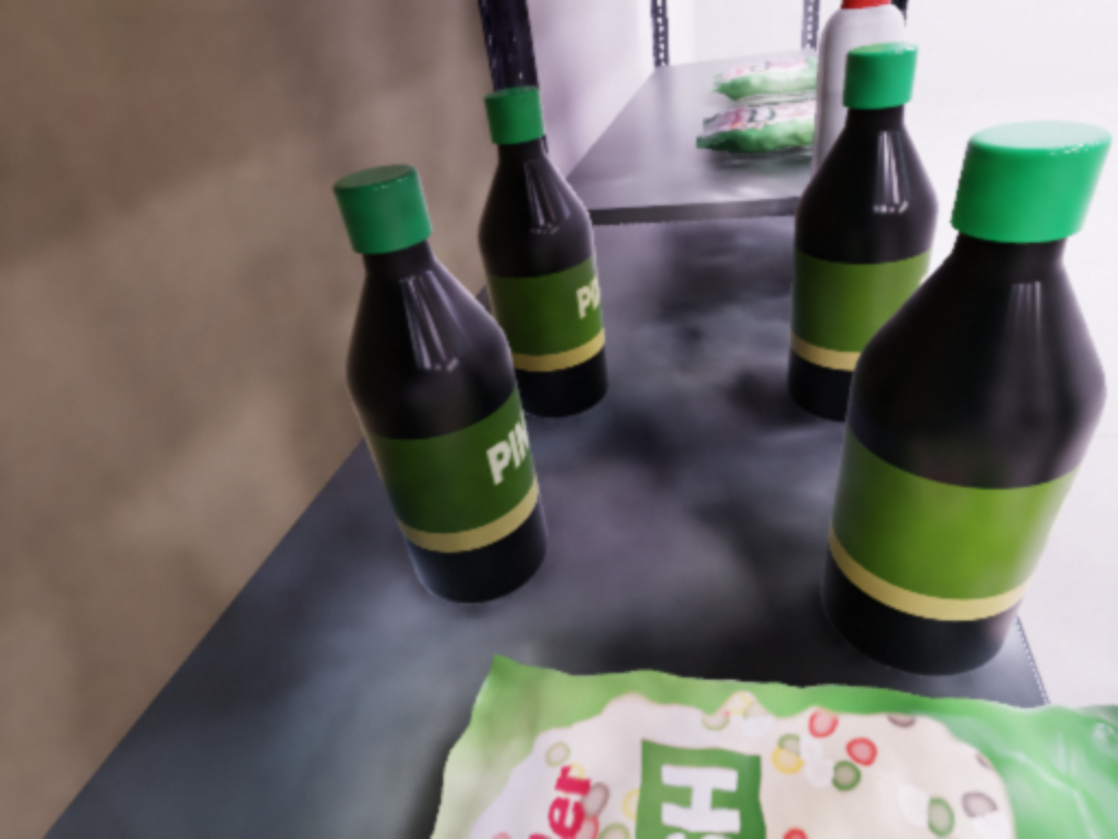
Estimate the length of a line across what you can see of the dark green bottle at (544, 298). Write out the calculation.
Real size ≈ 17.2 cm
Edges: (520, 142), (563, 416)
Size in the image = √((563 − 520)² + (416 − 142)²) = 277 px
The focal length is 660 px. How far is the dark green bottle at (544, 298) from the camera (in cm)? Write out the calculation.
Depth = focal length × real size ÷ size in the image = 660 × 17.2 ÷ 277 = 41.0 cm
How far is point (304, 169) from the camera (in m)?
0.414
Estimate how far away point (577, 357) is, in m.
0.428
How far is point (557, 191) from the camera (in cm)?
38.5
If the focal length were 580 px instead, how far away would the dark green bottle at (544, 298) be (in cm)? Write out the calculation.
Depth = focal length × real size ÷ size in the image = 580 × 17.2 ÷ 277 = 36.0 cm
